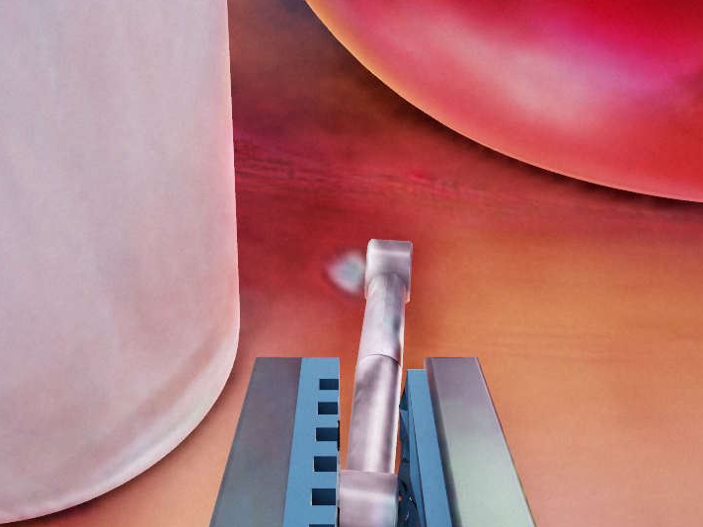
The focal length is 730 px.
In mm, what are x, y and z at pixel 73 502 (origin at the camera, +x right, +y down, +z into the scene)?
(-46, 39, 119)

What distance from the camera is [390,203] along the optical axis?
187 mm

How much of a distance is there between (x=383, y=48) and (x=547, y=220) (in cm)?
5.8

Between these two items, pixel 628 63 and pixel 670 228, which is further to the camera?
pixel 670 228

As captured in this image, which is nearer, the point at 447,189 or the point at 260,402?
the point at 260,402

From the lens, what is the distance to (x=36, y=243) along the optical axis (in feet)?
0.274

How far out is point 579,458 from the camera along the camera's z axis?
0.421ft

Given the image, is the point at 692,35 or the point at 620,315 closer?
the point at 692,35

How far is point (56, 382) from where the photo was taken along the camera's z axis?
9.9cm

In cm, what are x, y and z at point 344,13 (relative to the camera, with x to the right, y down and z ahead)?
(-0.2, -6.1, 17.8)

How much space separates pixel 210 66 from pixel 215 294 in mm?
39

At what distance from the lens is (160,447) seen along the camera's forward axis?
12.4 cm

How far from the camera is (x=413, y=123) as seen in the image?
0.217 meters

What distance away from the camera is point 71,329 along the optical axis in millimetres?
95

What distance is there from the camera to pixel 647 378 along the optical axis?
142 millimetres

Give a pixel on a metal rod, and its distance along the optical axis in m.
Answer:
(382, 278), 0.113 m

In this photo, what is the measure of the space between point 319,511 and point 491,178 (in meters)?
0.150
